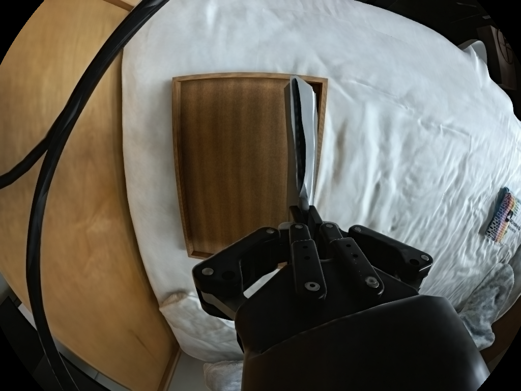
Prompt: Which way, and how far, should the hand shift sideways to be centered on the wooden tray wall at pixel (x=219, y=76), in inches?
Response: Left by 4.1 inches.

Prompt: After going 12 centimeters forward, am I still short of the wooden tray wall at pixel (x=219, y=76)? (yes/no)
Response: Yes.

